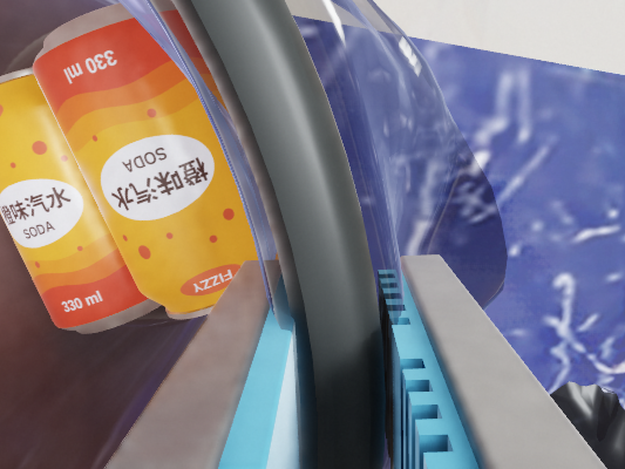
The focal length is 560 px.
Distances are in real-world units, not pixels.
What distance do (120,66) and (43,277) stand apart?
10.8cm

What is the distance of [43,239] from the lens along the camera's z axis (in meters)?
0.241

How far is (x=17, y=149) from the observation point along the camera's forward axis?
0.232m

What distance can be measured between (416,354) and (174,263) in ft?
0.550

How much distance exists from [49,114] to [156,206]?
0.234 ft

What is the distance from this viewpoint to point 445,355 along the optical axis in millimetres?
48

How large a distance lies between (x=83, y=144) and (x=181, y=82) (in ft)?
0.136

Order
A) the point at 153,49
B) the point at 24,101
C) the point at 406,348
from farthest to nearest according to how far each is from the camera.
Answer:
the point at 24,101 → the point at 153,49 → the point at 406,348

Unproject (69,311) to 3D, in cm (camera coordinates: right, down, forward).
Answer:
(-10.6, 3.4, 24.9)

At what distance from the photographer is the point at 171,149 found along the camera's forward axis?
199 millimetres

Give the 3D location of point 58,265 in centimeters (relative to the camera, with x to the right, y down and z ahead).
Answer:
(-10.8, 1.3, 24.3)

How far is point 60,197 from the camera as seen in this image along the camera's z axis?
237 millimetres

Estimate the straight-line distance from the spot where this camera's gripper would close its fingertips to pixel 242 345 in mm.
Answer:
32

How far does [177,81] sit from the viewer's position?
199mm

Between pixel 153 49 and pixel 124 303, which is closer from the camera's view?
pixel 153 49

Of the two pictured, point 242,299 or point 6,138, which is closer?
point 242,299

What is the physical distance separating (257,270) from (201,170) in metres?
0.135

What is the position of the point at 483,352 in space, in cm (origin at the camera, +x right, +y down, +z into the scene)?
(1.5, 1.0, 4.8)

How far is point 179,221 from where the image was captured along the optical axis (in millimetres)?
204

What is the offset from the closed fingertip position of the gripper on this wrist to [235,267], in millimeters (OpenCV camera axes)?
(-34, -2, 130)

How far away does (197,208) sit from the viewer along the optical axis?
204 millimetres

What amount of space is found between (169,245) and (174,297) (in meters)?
0.022

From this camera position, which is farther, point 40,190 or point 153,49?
point 40,190

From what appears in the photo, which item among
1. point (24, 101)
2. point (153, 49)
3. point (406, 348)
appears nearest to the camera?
point (406, 348)

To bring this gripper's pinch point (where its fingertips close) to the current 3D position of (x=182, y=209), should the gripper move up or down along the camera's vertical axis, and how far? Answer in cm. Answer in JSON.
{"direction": "up", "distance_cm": 2.4}

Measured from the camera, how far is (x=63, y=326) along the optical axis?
0.836 feet

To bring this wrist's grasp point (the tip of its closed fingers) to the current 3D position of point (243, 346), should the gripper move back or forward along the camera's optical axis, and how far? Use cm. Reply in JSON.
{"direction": "back", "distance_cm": 3.0}
